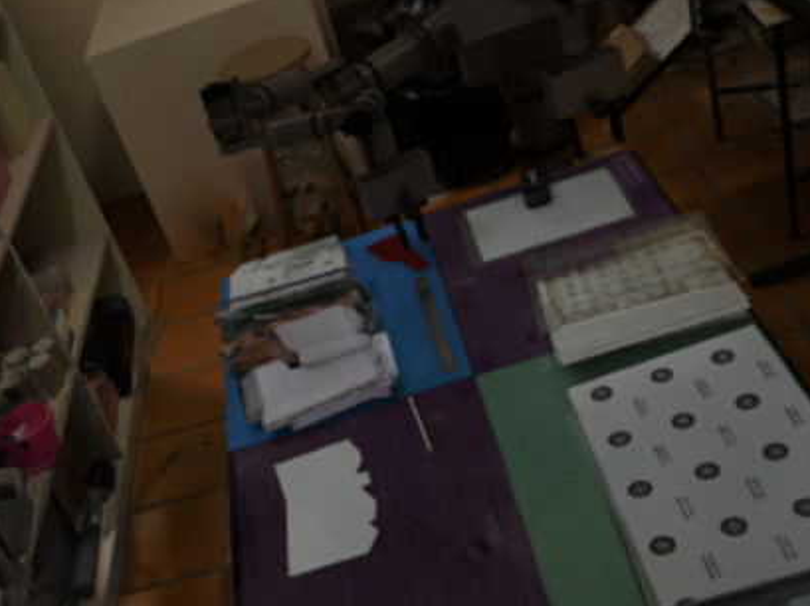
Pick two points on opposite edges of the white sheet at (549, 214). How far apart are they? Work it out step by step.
Physical span ~ 33.4 cm
Opposite edges: (463, 242), (627, 190)
Span in pixels = sqrt((627 - 463)**2 + (242 - 190)**2) = 172 px
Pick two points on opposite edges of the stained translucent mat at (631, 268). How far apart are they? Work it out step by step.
Physical span ~ 34.0 cm
Opposite edges: (528, 297), (724, 243)
Span in pixels = sqrt((724 - 528)**2 + (297 - 243)**2) = 203 px
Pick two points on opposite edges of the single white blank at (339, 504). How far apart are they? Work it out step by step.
Physical span ~ 13.6 cm
Opposite edges: (287, 516), (370, 497)
Span in pixels = sqrt((370 - 287)**2 + (516 - 497)**2) = 85 px
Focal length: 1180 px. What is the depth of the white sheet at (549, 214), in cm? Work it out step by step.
Distance from the camera = focal length * physical span / span in pixels = 1180 * 33.4 / 172 = 229.1 cm
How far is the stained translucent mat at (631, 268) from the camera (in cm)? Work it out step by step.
Distance from the camera = focal length * physical span / span in pixels = 1180 * 34.0 / 203 = 197.6 cm
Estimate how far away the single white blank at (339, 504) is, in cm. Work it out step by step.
Distance from the camera = focal length * physical span / span in pixels = 1180 * 13.6 / 85 = 188.8 cm
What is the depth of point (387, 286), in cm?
233.3
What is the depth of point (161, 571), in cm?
310.8
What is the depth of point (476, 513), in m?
1.745
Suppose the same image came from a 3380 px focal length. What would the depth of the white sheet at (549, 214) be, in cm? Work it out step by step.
Distance from the camera = focal length * physical span / span in pixels = 3380 * 33.4 / 172 = 656.3 cm
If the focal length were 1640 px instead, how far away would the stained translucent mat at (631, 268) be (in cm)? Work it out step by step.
Distance from the camera = focal length * physical span / span in pixels = 1640 * 34.0 / 203 = 274.7 cm
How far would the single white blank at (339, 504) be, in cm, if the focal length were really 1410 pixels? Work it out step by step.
Distance from the camera = focal length * physical span / span in pixels = 1410 * 13.6 / 85 = 225.6 cm
